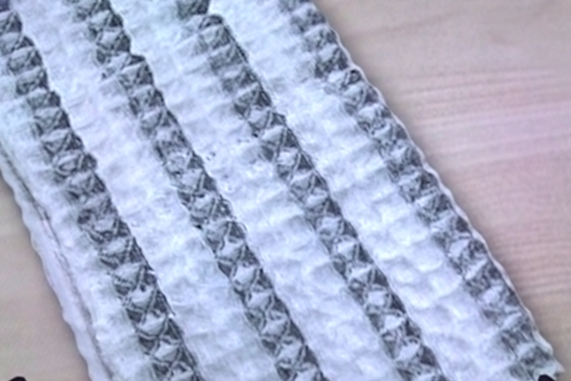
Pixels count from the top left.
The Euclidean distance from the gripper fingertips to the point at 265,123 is 4 inches.
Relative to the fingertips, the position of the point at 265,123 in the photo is higher.
